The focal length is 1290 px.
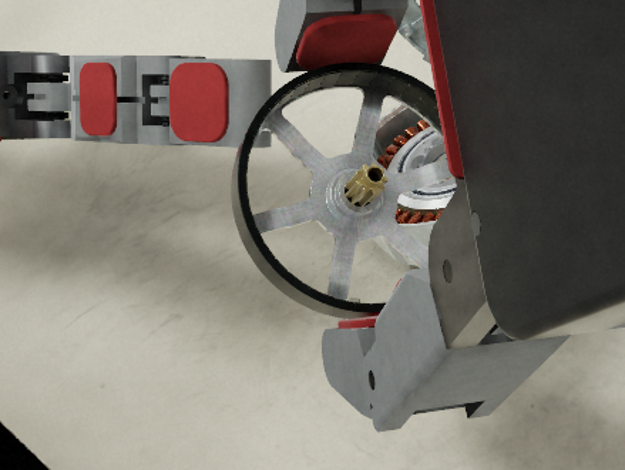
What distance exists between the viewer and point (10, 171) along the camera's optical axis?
77.6 cm

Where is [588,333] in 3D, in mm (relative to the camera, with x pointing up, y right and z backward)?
(-38, 105, -487)

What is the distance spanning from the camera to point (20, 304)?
0.669 meters

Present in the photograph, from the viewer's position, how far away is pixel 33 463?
1709 millimetres

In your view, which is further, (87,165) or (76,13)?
(76,13)

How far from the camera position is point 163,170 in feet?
2.310

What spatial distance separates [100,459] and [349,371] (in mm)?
195

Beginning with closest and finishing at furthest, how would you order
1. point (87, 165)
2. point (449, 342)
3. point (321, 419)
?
point (449, 342), point (321, 419), point (87, 165)

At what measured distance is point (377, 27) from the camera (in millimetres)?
418

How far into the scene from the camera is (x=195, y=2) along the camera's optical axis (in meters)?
0.835

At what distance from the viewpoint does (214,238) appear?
0.637 metres

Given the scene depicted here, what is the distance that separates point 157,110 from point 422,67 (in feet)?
0.595

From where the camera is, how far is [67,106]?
1.913 ft

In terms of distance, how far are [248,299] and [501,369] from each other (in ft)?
0.870

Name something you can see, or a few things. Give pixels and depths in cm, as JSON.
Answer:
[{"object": "silver spoked rotor", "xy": [336, 188], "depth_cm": 43.5}]

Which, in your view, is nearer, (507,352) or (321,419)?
(507,352)

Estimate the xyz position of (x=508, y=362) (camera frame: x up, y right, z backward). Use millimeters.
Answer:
(-33, 51, -333)

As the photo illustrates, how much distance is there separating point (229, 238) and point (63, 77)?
0.364 feet
